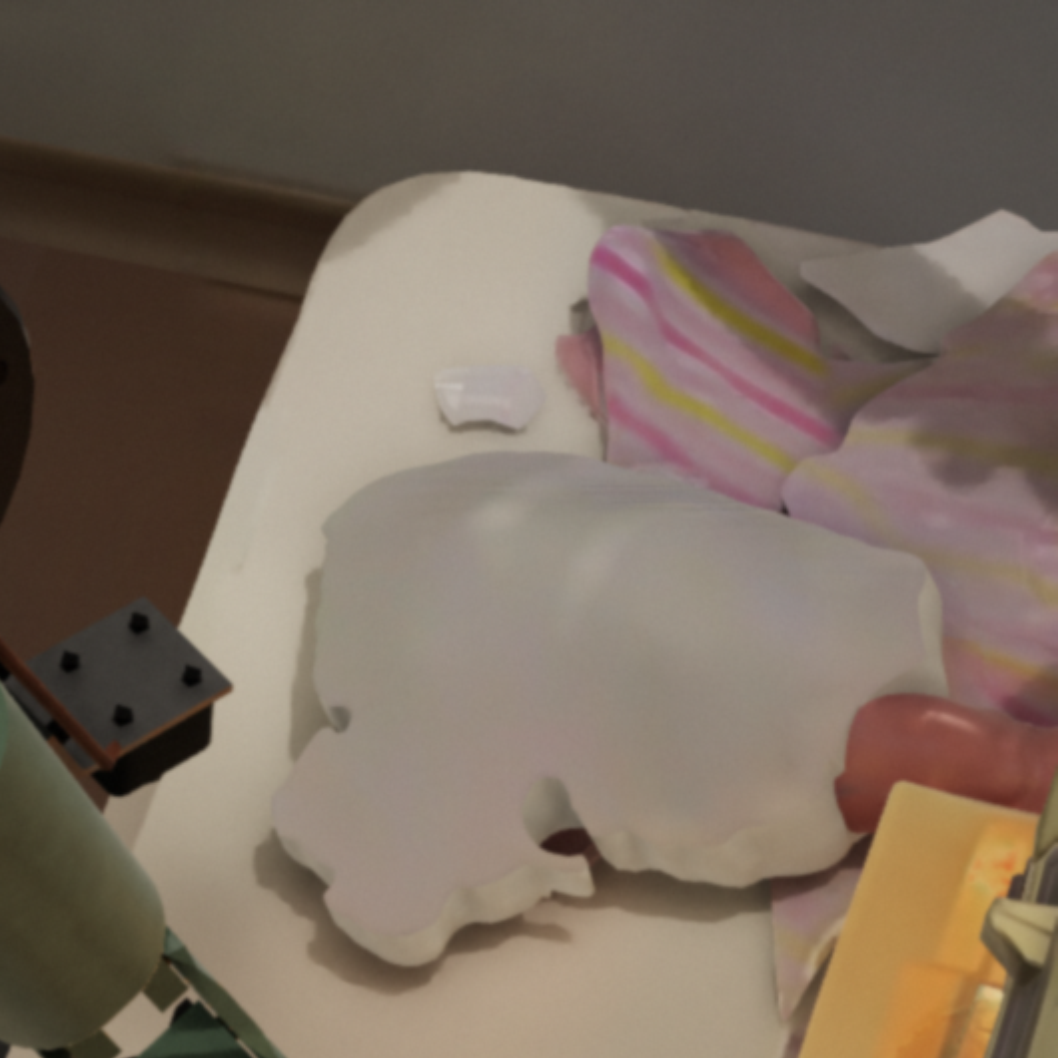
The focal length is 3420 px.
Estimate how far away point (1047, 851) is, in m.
0.65
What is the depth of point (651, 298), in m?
1.02
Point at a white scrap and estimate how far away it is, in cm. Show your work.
Pixel: (508, 388)
Endpoints: (437, 397), (546, 397)
Span in pixels = 546 - 437 = 109 px
Physical span ≈ 3.3 cm
Depth = focal length × physical span / span in pixels = 3420 × 3.3 / 109 = 103.5 cm
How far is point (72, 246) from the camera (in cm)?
206.3
